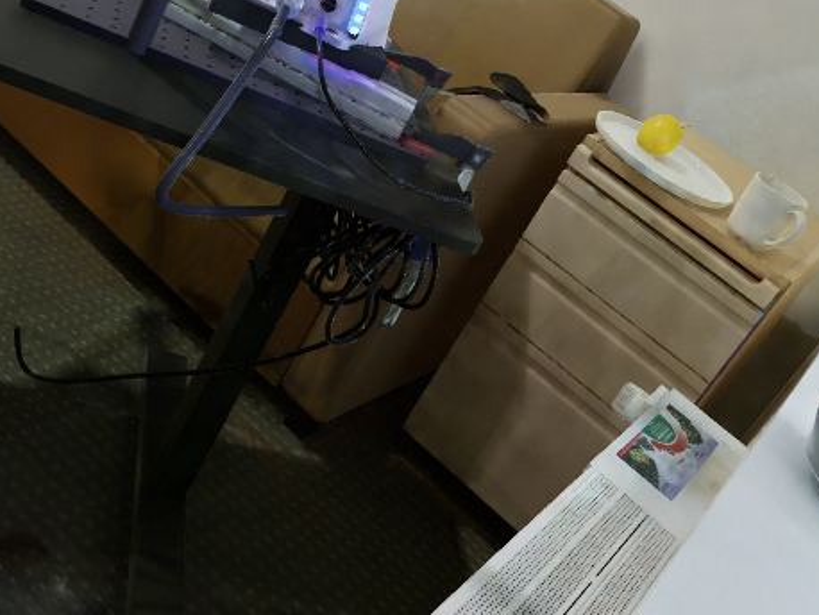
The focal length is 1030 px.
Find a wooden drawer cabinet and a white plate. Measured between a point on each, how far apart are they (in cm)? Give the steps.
Wooden drawer cabinet: at (685, 306), depth ≈ 161.6 cm
White plate: at (673, 167), depth ≈ 175.0 cm
Gap across the image ≈ 22.6 cm
Depth gap = 175.0 - 161.6 = 13.4 cm
Straight-line distance = √(gap across the image² + depth gap²) = √(22.6² + 13.4²) = 26.3 cm
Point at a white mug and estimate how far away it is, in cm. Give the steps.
Pixel: (753, 226)
Edges: (740, 198), (799, 235)
Size in pixels = √((799 - 740)² + (235 - 198)²) = 70 px
True size ≈ 11.0 cm
Distance = focal length × true size / size in pixels = 1030 × 11.0 / 70 = 161.9 cm
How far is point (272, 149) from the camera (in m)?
1.014
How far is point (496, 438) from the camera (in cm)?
181.6
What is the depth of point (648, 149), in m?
1.730
